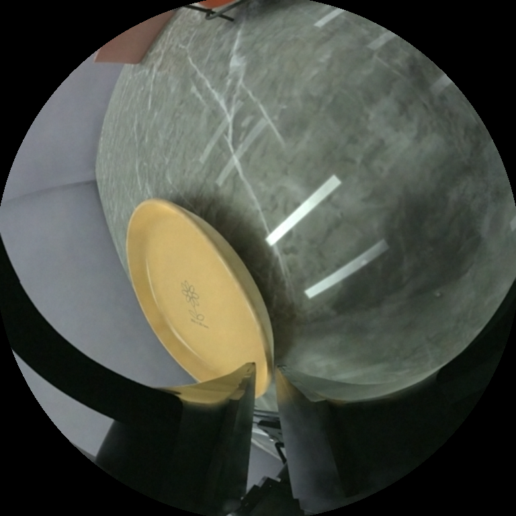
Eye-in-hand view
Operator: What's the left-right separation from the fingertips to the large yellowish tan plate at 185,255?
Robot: Left: 6.4 cm
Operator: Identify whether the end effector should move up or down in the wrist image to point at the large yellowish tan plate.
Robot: Up
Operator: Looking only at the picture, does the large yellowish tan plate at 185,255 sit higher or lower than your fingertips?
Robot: Higher
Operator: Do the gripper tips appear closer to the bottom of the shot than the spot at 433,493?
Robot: No
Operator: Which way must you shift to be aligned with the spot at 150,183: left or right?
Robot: Left
